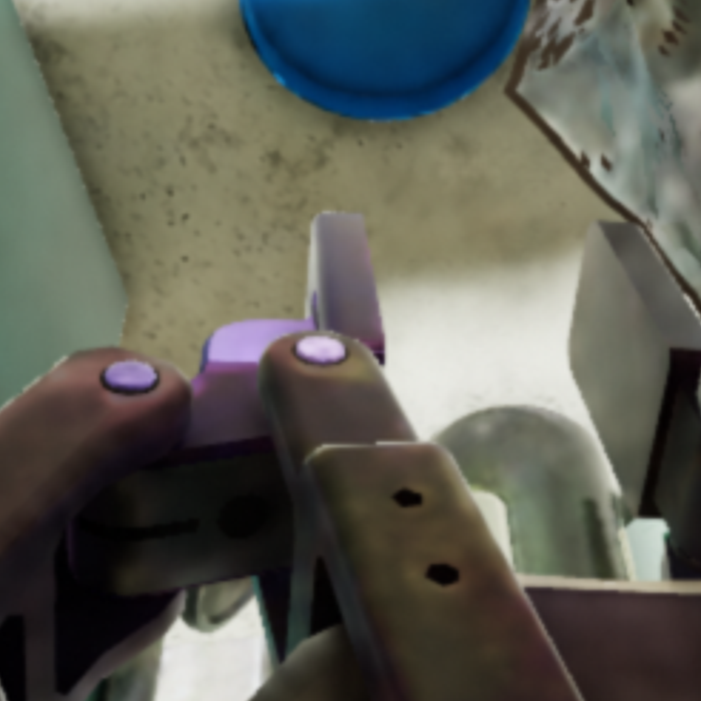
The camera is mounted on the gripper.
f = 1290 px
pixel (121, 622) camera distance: 4.9in
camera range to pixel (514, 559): 18.8in
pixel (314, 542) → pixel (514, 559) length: 15.1in
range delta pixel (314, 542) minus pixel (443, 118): -14.1in
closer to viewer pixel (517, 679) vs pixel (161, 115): pixel (517, 679)
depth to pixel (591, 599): 4.0in
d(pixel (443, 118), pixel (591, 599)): 14.7in
